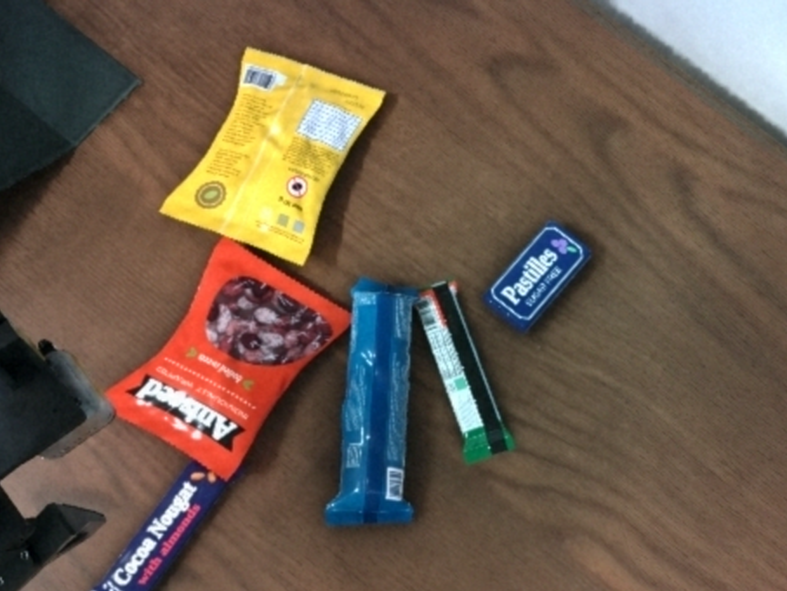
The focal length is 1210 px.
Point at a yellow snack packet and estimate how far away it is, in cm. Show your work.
Location: (245, 181)
Endpoints: (222, 128), (331, 180)
Size in the image = sqrt((331 - 222)^2 + (180 - 128)^2) = 121 px
Physical size ≈ 9.5 cm
Depth = focal length * physical size / size in the image = 1210 * 9.5 / 121 = 95.0 cm
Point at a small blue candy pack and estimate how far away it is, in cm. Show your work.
Location: (527, 272)
Endpoints: (500, 318), (573, 234)
Size in the image = sqrt((573 - 500)^2 + (318 - 234)^2) = 111 px
Physical size ≈ 8.2 cm
Depth = focal length * physical size / size in the image = 1210 * 8.2 / 111 = 89.4 cm
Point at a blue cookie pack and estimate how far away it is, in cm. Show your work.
Location: (379, 461)
Endpoints: (368, 522), (376, 281)
Size in the image = sqrt((376 - 368)^2 + (522 - 281)^2) = 241 px
Physical size ≈ 17.4 cm
Depth = focal length * physical size / size in the image = 1210 * 17.4 / 241 = 87.4 cm
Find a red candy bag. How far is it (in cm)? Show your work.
Location: (235, 345)
Endpoints: (166, 439), (289, 276)
Size in the image = sqrt((289 - 166)^2 + (439 - 276)^2) = 204 px
Physical size ≈ 14.7 cm
Depth = focal length * physical size / size in the image = 1210 * 14.7 / 204 = 87.2 cm
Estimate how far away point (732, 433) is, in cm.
88.6
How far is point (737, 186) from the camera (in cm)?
94.0
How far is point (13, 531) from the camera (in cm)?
57.8
